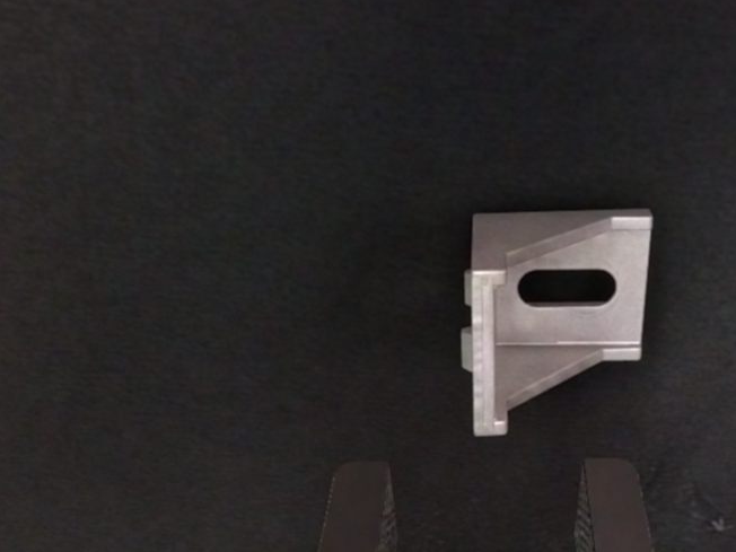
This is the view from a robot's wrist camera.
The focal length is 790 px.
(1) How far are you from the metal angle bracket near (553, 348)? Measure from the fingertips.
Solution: 69 mm
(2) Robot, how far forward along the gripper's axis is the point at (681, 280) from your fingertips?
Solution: 77 mm
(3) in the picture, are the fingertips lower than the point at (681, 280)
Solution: Yes
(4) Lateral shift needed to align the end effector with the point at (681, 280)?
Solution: Right 46 mm
